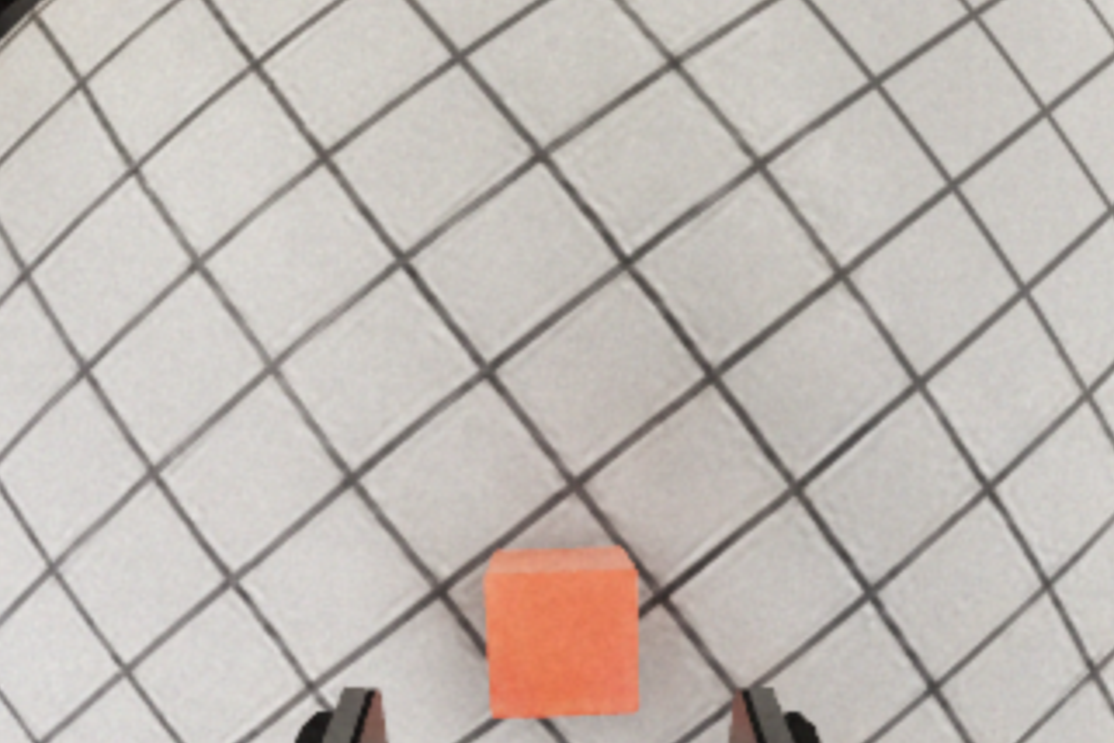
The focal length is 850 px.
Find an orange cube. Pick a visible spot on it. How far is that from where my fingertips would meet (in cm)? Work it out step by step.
Where the fingertips would meet: pixel (558, 725), depth ≈ 16.3 cm
Orange cube: pixel (574, 650), depth ≈ 19.4 cm
Forward = object depth − fingertip depth = 19.4 − 16.3 = 3.1 cm
Right of the fingertips ≈ 0.4 cm
Down from the fingertips ≈ -0.8 cm
Total distance = √(forward² + right² + down²) = √(3.1² + 0.4² + (-0.8)²) = 3.2 cm
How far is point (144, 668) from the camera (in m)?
0.227
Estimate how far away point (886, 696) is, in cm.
23.1
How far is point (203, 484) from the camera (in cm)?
22.6
